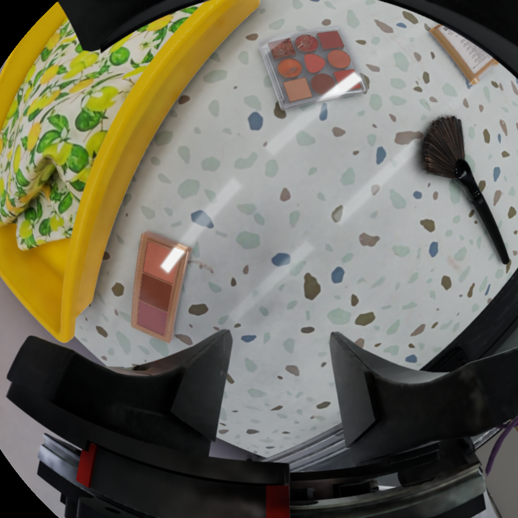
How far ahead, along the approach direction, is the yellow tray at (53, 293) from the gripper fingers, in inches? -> 1.2
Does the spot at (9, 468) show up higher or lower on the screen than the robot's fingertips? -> Lower.
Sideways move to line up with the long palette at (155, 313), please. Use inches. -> 4.7 to the left
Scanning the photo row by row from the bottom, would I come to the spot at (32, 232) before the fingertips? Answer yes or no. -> No.
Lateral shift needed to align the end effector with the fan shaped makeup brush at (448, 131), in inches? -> 5.9 to the right
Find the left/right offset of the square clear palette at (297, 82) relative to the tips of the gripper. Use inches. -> 0.6 to the right
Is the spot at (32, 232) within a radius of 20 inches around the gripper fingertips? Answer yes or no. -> Yes.
